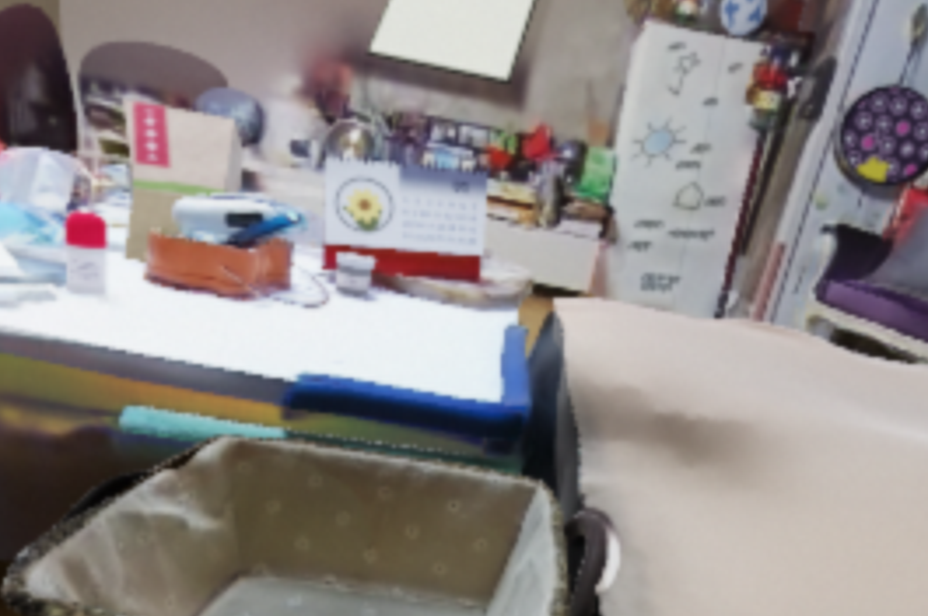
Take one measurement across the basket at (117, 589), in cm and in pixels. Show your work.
Actual size ≈ 25.1 cm
Opposite edges: (25, 550), (594, 586)
Size in pixels = √((594 − 25)² + (586 − 550)²) = 570 px
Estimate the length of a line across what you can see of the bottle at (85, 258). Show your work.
Actual size ≈ 8.7 cm
Opposite edges: (85, 210), (85, 296)
Size in pixels = 296 − 210 = 86 px
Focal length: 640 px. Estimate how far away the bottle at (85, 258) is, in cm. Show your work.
Depth = focal length × actual size / size in pixels = 640 × 8.7 / 86 = 64.7 cm
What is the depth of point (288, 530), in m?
0.41
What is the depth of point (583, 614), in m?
0.30
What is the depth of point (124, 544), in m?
0.33
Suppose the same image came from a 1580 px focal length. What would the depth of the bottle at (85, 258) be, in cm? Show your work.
Depth = focal length × actual size / size in pixels = 1580 × 8.7 / 86 = 159.8 cm
